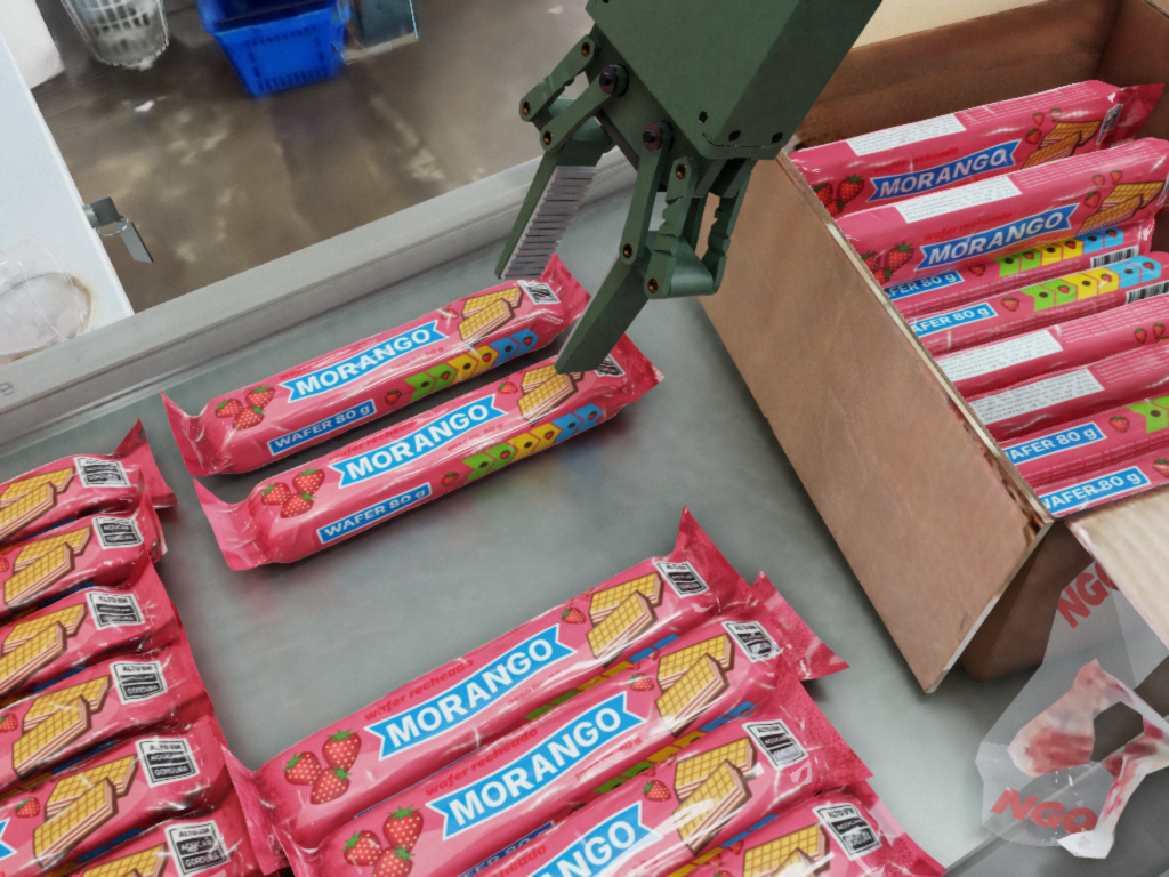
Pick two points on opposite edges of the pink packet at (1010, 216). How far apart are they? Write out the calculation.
Actual size ≈ 4.4 cm
Opposite edges: (1000, 174), (1020, 252)
Apparent size = √((1020 - 1000)² + (252 - 174)²) = 81 px
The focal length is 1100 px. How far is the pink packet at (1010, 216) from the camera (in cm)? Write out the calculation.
Depth = focal length × actual size / apparent size = 1100 × 4.4 / 81 = 59.8 cm
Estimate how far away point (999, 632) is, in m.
0.45
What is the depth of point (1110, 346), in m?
0.55
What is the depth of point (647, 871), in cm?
41.1
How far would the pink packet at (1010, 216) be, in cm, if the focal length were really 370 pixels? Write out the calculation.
Depth = focal length × actual size / apparent size = 370 × 4.4 / 81 = 20.1 cm
